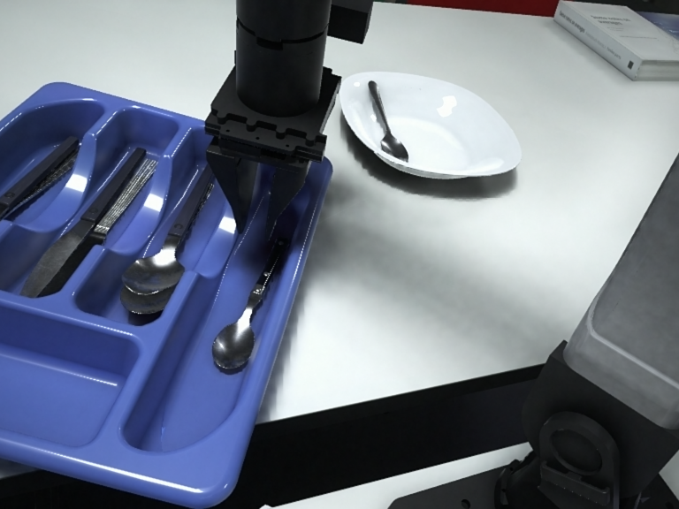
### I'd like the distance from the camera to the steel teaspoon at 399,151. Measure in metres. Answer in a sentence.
It's about 0.659 metres away.

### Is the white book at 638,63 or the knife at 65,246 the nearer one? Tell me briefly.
Closer: the knife

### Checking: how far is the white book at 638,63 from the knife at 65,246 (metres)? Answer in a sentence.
My estimate is 0.963 metres.

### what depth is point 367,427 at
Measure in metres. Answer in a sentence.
I'd estimate 1.237 metres.

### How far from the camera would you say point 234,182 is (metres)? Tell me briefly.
Maybe 0.395 metres.

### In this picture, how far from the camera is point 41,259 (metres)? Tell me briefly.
0.436 metres, roughly.

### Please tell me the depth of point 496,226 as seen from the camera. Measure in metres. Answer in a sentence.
The depth is 0.606 metres.

